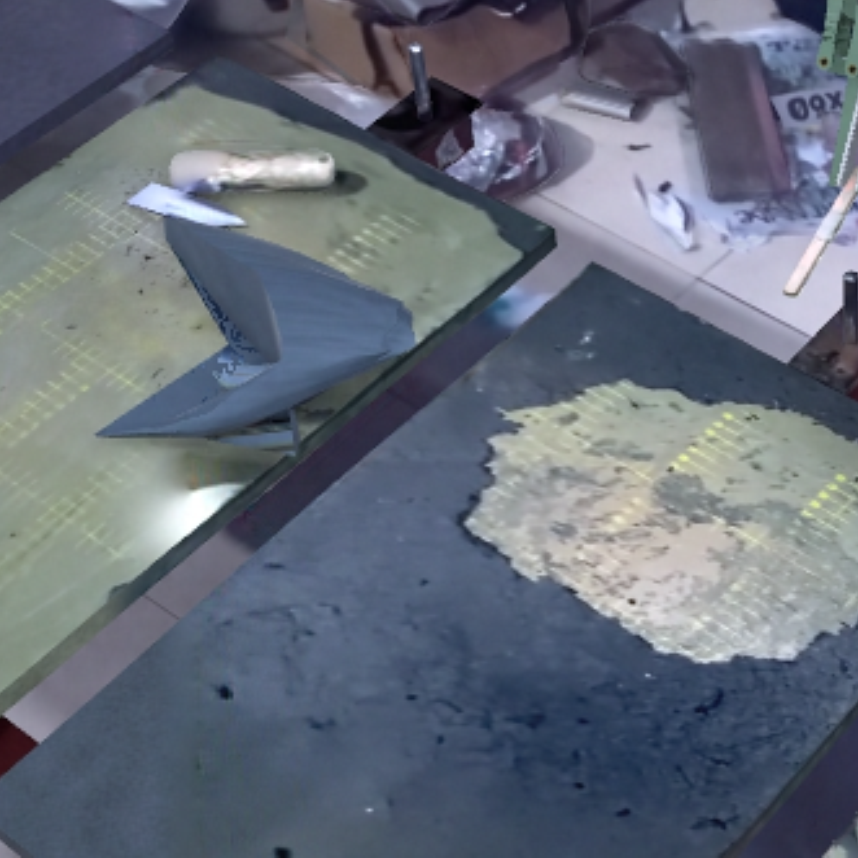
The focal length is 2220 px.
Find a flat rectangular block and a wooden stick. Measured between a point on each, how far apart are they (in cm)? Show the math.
Flat rectangular block: pixel (745, 130), depth ≈ 332.6 cm
Wooden stick: pixel (797, 278), depth ≈ 141.2 cm
Gap across the image ≈ 18.5 cm
Depth gap = 332.6 - 141.2 = 191.4 cm
Distance = √(gap across the image² + depth gap²) = √(18.5² + 191.4²) = 192.3 cm
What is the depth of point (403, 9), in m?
3.20
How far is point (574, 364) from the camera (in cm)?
171.4
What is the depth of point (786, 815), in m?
2.48
